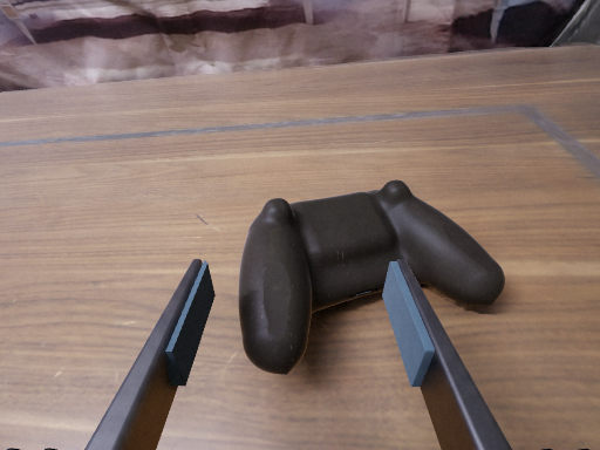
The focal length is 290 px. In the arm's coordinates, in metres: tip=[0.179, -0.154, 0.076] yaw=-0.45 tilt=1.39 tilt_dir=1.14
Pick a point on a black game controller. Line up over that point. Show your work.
Black game controller: pixel (387, 223)
Spot straight below the gripper: (303, 304)
Offset right in the image ≈ 0.057 m
Offset up in the image ≈ 0.068 m
Image right, in the arm's axes = (cos(yaw), sin(yaw)) = (cos(-0.45), sin(-0.45)) = (0.900, -0.435)
Image up, in the arm's axes = (-sin(yaw), cos(yaw)) = (0.435, 0.900)
Move = offset right · image right + offset up · image up = 0.057 · (0.900, -0.435) + 0.068 · (0.435, 0.900) = (0.081, 0.036) m
Goal = tip + move = (0.179, -0.154) + (0.081, 0.036) = (0.260, -0.118) m
Distance to move = √(0.081² + 0.036²) = 0.089 m
Lined up already (within 0.02 m)? 0.089 ≥ 0.02, so no
